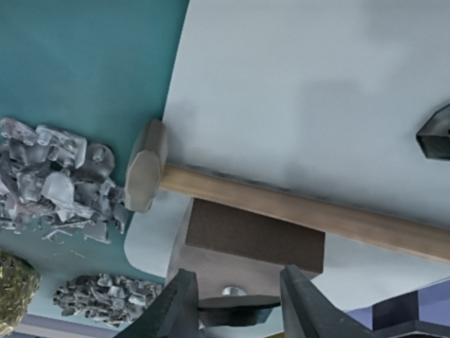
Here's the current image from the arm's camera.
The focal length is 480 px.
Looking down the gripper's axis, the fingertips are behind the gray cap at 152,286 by 196 millimeters.
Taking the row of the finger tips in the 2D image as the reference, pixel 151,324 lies below it.
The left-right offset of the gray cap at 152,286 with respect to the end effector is 80 millimeters to the left.
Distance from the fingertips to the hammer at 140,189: 120 millimeters.
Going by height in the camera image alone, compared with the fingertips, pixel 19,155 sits higher.
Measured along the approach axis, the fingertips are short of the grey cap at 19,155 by 111 millimeters.
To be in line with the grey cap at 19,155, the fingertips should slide 111 millimeters to the left.
